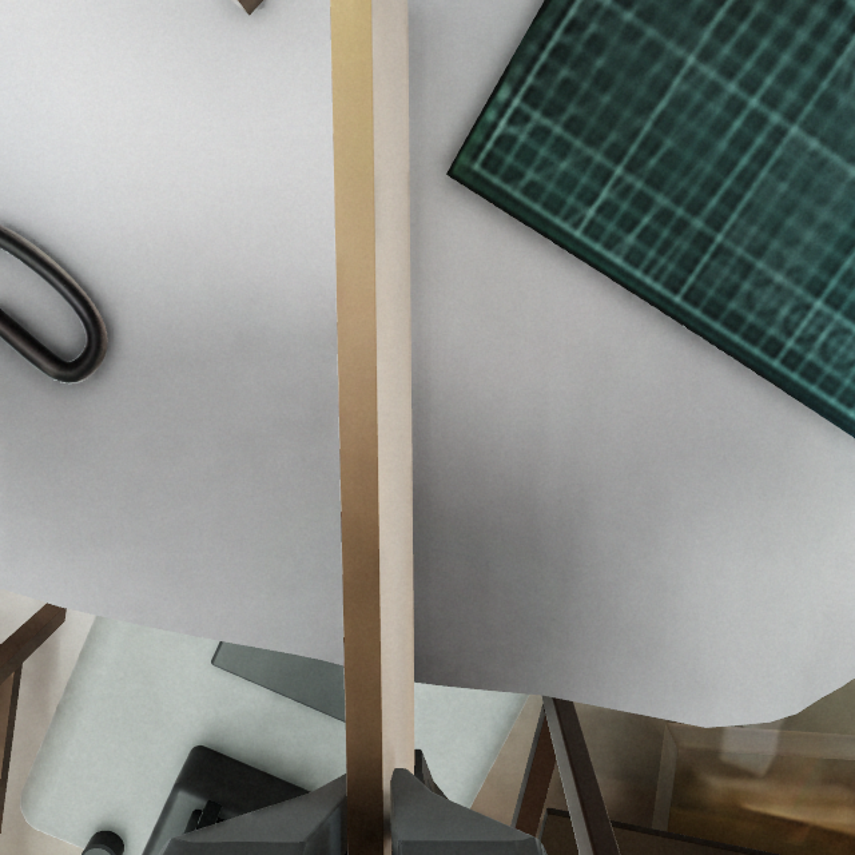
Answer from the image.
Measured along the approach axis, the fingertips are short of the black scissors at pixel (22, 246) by 0.204 m.
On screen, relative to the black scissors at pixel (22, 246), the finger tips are lower.
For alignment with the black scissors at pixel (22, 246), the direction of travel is left.
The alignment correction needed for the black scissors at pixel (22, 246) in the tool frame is 0.156 m left and 0.125 m up.
